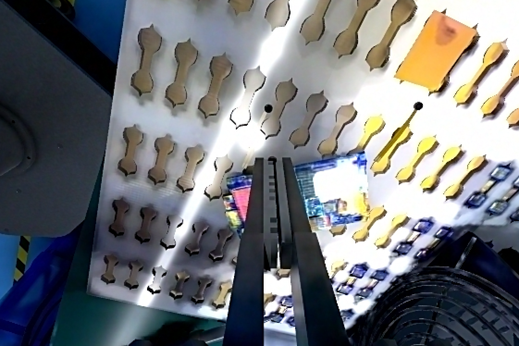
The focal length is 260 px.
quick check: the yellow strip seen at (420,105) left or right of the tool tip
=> Right!
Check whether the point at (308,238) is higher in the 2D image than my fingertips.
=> No.
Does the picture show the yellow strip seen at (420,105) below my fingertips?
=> No.
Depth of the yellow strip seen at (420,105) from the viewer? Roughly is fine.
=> Maybe 12 cm.
